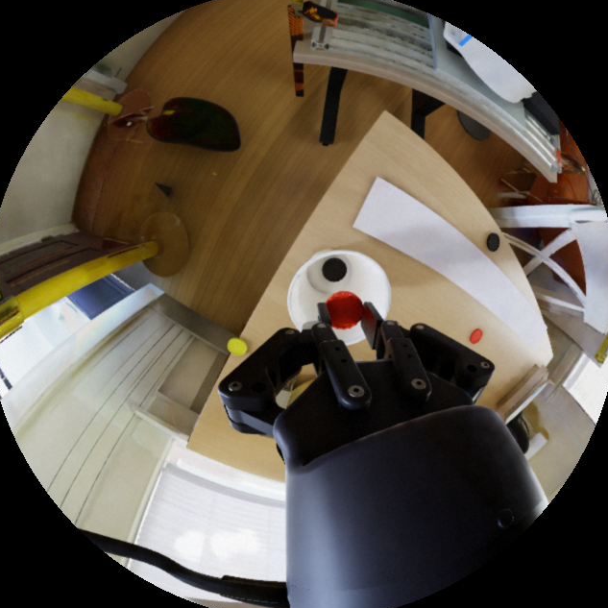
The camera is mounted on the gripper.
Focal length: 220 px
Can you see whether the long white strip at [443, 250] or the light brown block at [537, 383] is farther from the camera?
The light brown block
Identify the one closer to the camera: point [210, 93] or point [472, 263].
Point [472, 263]
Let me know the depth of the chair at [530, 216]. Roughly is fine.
23 cm
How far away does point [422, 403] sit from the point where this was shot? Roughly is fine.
7 cm
